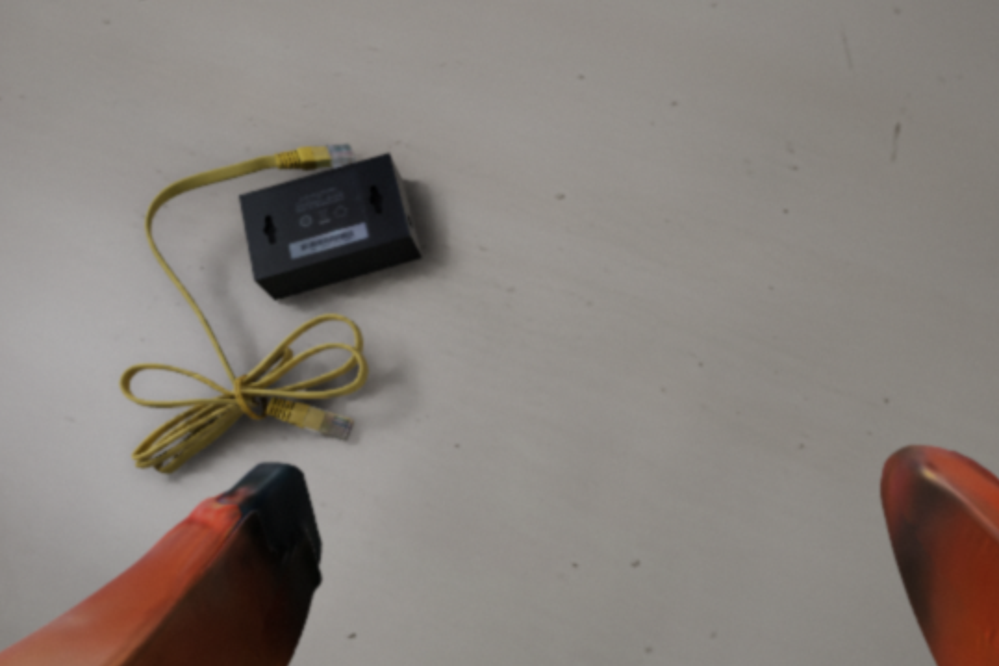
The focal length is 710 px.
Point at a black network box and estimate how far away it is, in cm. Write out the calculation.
Location: (364, 208)
Edges: (248, 250), (409, 204)
Apparent size = √((409 - 248)² + (250 - 204)²) = 167 px
Physical size ≈ 8.5 cm
Distance from the camera = focal length × physical size / apparent size = 710 × 8.5 / 167 = 36.1 cm
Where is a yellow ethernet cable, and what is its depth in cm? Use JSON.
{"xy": [243, 394], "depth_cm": 34.4}
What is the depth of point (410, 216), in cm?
38.5
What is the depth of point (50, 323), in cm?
38.3
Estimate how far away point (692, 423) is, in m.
0.35
